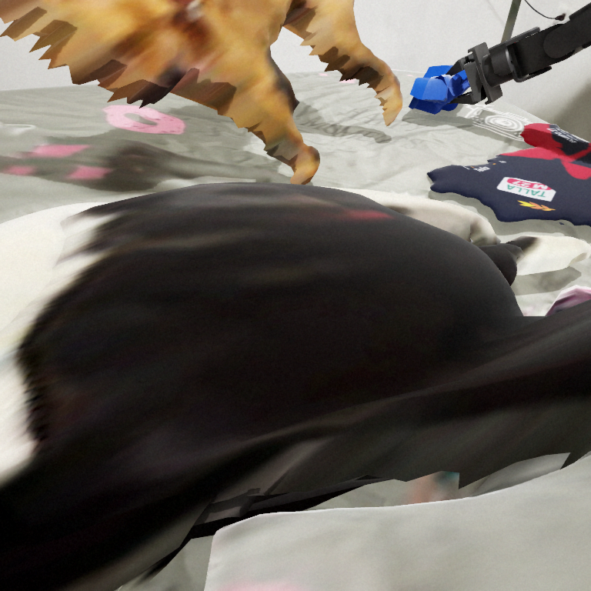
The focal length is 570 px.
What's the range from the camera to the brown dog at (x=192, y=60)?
744mm
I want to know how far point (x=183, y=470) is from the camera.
329mm
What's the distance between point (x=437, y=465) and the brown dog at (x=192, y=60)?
638mm
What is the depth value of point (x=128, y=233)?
559mm
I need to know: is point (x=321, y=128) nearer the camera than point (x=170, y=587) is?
no
